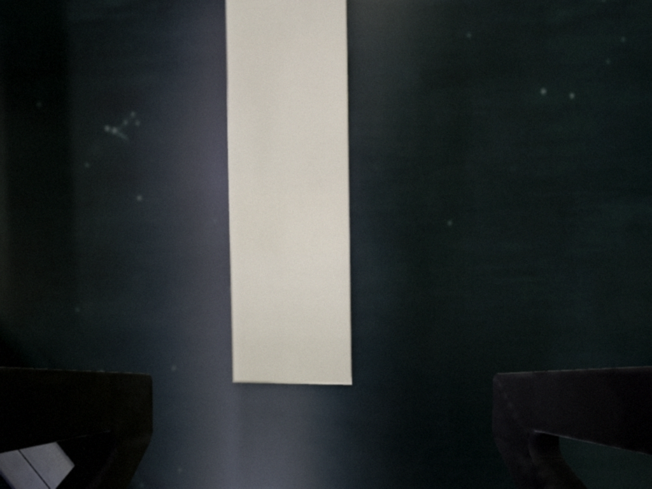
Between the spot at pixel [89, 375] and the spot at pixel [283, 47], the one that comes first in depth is the spot at pixel [89, 375].
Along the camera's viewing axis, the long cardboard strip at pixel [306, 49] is 16.1 centimetres out.
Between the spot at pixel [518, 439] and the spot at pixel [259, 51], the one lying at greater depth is the spot at pixel [259, 51].
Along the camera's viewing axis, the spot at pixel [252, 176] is 16.2 centimetres out.
